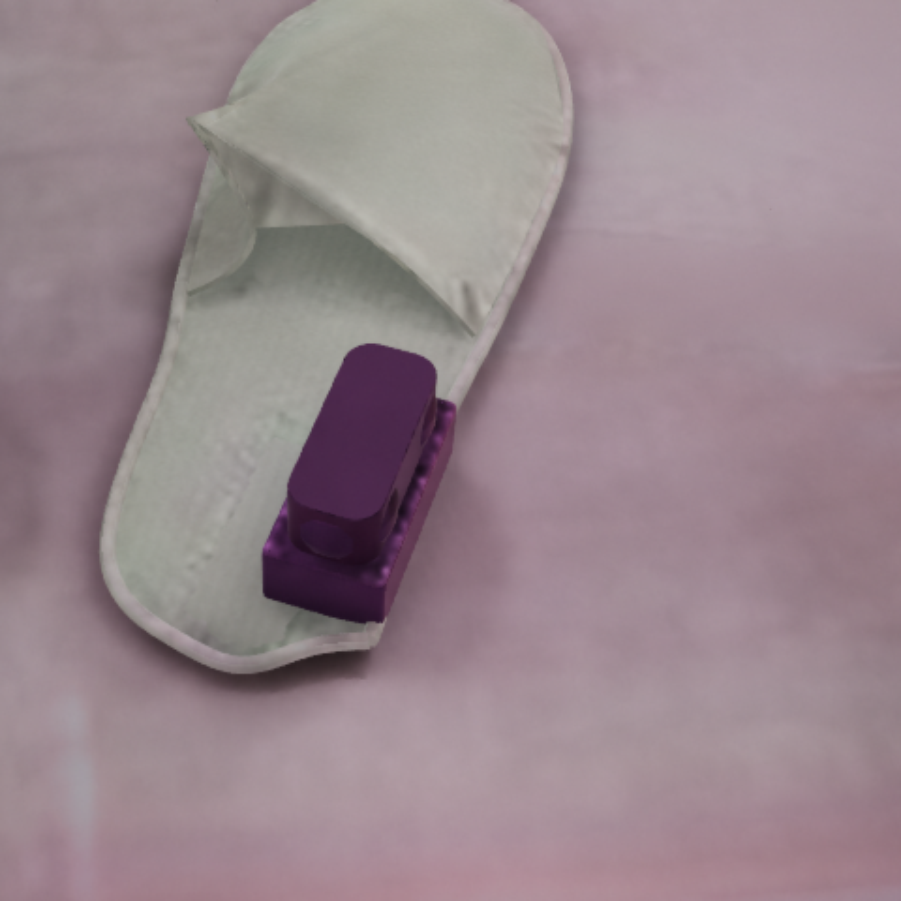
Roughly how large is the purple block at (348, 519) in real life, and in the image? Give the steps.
Real size ≈ 7.0 cm
Endpoints: (313, 611), (414, 353)
Apparent size = √((414 − 313)² + (611 − 353)²) = 277 px
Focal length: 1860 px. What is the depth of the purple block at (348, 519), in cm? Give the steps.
Distance = focal length × real size / apparent size = 1860 × 7.0 / 277 = 47.0 cm
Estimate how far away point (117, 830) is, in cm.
43.4
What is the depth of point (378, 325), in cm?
52.5
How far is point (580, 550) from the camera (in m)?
0.483
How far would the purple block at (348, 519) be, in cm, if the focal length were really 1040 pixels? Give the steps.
Distance = focal length × real size / apparent size = 1040 × 7.0 / 277 = 26.3 cm
